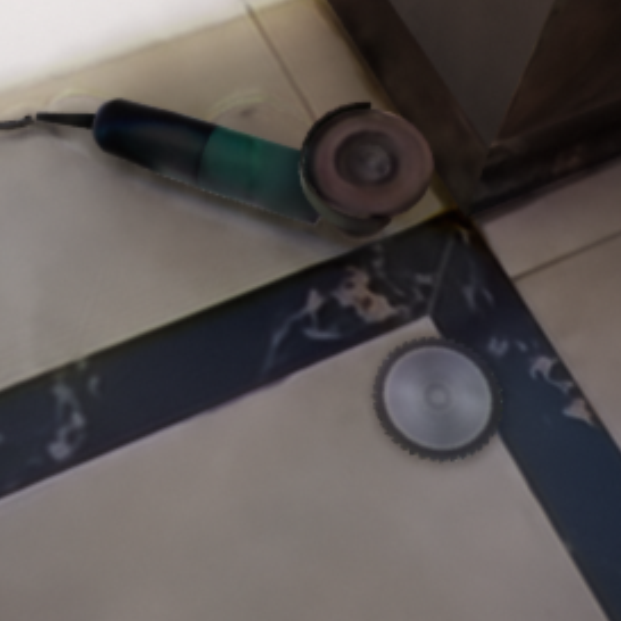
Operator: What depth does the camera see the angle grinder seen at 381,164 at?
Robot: I'd say 67.5 centimeters.
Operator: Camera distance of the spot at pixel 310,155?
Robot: Somewhere near 67.9 centimeters.
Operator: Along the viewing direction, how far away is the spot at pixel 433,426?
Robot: It's 69.1 centimeters away.
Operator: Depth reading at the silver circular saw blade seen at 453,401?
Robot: 70.1 centimeters.
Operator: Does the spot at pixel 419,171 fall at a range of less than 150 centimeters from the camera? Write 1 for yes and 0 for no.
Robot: 1
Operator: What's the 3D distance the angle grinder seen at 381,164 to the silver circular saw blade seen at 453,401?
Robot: Estimated: 20.4 centimeters.
